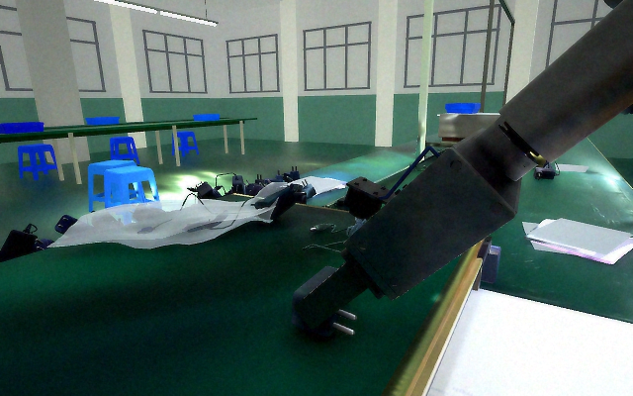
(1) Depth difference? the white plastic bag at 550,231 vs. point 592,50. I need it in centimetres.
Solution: 56.1 cm.
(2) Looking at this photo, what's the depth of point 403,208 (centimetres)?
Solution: 19.4 cm.
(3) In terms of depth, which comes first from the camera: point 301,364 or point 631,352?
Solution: Point 301,364.
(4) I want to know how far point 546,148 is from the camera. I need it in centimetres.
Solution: 20.2 cm.
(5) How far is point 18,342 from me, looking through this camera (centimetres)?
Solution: 30.7 cm.
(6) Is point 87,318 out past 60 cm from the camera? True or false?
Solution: False.
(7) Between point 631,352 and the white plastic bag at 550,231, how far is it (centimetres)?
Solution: 37.0 cm.
